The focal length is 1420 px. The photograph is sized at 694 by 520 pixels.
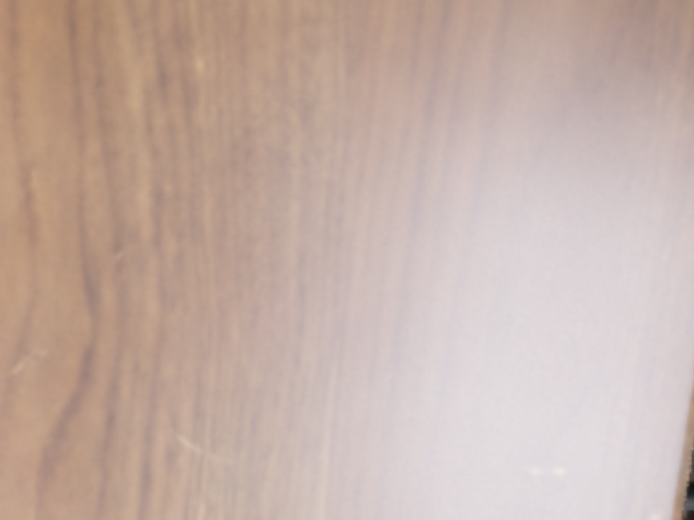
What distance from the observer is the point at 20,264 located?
0.43 metres

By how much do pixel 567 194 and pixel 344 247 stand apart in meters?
0.07

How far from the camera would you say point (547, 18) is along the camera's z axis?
391 millimetres

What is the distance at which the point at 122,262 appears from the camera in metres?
0.42

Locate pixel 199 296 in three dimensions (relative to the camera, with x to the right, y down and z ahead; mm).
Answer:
(-43, 11, 422)

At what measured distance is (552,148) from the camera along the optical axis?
39.9 cm

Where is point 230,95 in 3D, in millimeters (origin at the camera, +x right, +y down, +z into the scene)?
(-32, -46, 407)

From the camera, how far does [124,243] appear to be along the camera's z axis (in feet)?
1.38

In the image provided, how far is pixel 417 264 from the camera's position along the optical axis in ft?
1.35

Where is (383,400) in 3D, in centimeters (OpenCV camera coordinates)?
(1.1, 4.2, 42.3)

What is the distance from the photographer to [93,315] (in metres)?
0.43

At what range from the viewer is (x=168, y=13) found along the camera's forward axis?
1.325ft

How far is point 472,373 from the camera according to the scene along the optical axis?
418 mm
